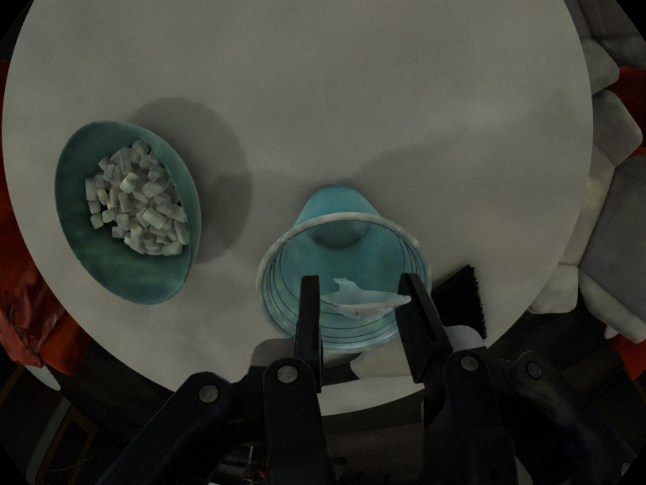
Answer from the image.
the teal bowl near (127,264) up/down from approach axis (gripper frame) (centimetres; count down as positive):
7.2
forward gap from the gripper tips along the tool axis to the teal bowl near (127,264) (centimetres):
11.3
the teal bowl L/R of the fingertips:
left
